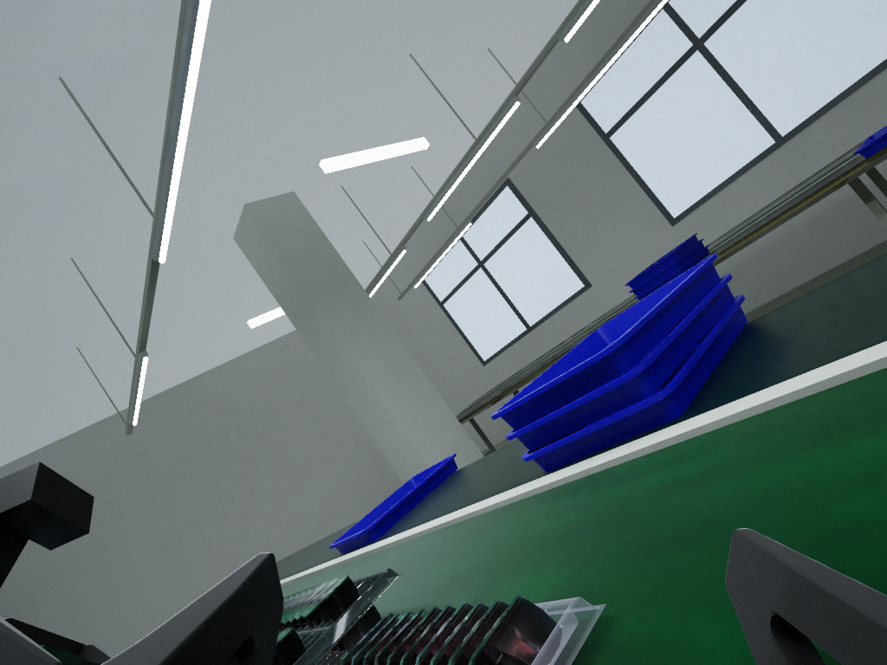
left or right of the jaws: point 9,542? left
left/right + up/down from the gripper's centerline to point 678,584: right: 16.8 centimeters, down: 24.8 centimeters
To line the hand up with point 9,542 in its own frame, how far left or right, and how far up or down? left: 24.2 centimeters, down: 12.0 centimeters
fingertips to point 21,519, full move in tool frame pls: left: 23.1 centimeters, down: 10.5 centimeters, forward: 13.7 centimeters
